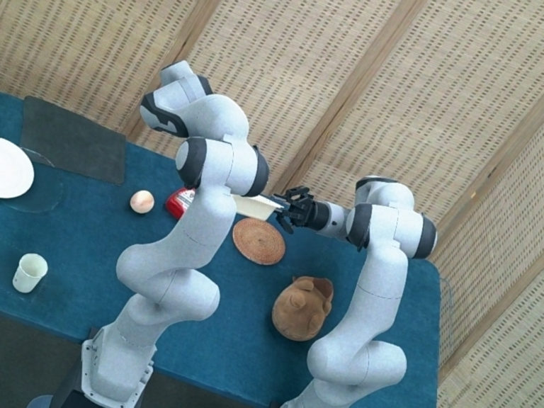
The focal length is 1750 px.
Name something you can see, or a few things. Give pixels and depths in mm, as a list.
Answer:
- round woven coaster [253, 246]: 4781 mm
- dark gray cloth [58, 129]: 4741 mm
- brown plush animal [301, 315]: 4556 mm
- white paper cup [27, 269]: 4369 mm

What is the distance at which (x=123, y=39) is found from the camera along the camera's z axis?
4.946 meters

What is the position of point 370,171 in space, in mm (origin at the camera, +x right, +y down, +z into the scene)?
(294, -96, 5212)

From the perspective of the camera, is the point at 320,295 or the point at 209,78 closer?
the point at 320,295

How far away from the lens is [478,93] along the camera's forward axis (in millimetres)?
4954

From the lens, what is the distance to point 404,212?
4193 mm

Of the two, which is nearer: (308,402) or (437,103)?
(308,402)

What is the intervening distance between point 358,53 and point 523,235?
685 mm

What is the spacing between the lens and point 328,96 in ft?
16.465

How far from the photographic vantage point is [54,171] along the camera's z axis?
4644 millimetres

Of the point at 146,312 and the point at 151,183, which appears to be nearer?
the point at 146,312

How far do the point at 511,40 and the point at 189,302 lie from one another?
1.306m

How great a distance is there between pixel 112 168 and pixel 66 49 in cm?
47.6

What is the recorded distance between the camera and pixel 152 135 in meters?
5.194

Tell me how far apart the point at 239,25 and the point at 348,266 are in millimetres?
735

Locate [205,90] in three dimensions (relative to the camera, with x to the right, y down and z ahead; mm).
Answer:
(-164, -278, 4282)

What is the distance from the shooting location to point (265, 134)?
5.150 meters

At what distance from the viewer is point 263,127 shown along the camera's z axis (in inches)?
201.91
